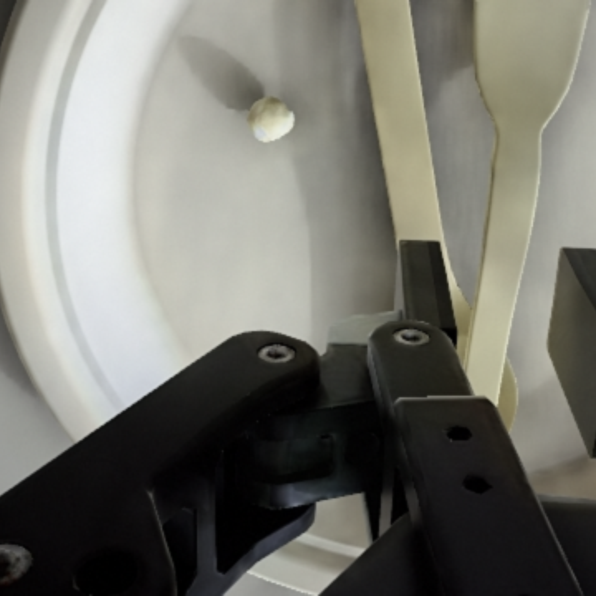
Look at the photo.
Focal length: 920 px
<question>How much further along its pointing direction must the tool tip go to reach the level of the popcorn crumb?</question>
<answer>4.7 centimetres more.</answer>
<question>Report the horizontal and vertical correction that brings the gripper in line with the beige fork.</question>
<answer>The move is 1.1 centimetres right and 2.7 centimetres up.</answer>
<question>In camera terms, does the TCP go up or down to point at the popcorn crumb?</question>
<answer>Nudge it up.</answer>
